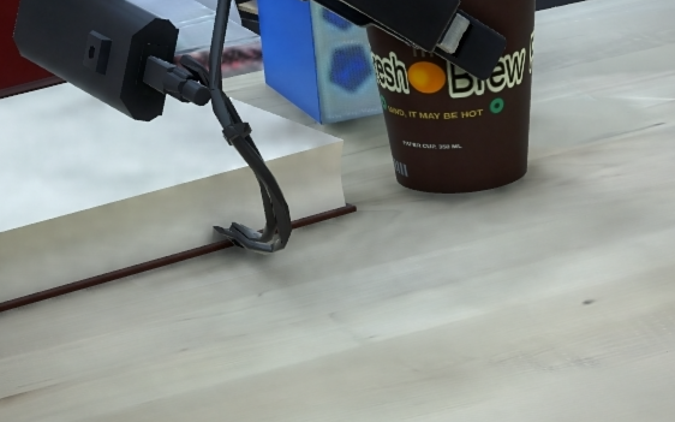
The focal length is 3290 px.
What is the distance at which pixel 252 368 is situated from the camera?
130.8 cm

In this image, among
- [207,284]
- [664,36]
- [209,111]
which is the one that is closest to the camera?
[207,284]

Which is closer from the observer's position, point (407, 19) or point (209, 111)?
point (407, 19)

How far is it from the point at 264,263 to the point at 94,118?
0.497 ft

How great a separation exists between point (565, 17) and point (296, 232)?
36.9 centimetres

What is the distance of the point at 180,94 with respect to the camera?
1342 millimetres

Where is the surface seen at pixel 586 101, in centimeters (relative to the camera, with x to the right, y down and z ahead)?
(12.4, -5.4, 163.0)

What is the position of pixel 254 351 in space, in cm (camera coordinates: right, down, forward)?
(-3.4, 5.7, 132.6)

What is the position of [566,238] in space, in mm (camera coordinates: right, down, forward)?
(100, 12, 1430)

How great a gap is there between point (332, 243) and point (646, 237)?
5.47 inches

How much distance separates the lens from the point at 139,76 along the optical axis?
1.37m

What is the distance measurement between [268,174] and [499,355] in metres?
0.12

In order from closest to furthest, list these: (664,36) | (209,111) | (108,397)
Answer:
(108,397) < (209,111) < (664,36)

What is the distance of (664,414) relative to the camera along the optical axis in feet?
4.02

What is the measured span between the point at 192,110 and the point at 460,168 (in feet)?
0.44

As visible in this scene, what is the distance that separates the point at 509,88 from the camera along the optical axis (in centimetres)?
149.1

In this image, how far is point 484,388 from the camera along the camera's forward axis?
4.153 feet

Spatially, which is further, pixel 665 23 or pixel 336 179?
pixel 665 23

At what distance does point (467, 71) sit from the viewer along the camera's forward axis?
146.5 cm

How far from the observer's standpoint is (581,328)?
4.333 ft

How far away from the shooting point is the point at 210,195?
144.9 centimetres

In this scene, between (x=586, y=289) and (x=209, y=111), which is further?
(x=209, y=111)

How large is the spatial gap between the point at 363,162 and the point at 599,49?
21.1 cm
